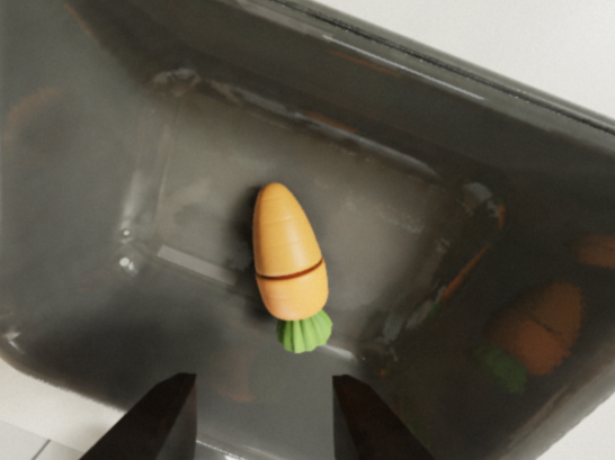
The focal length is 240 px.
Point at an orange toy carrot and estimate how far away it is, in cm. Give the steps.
Pixel: (285, 233)
Opposite edges: (287, 188), (287, 277)
Size in pixels = 277 - 188 = 89 px
True size ≈ 4.5 cm
Distance from the camera = focal length · true size / size in pixels = 240 · 4.5 / 89 = 12.1 cm
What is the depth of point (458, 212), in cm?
13.4
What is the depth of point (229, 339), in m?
0.150
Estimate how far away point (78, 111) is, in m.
0.102
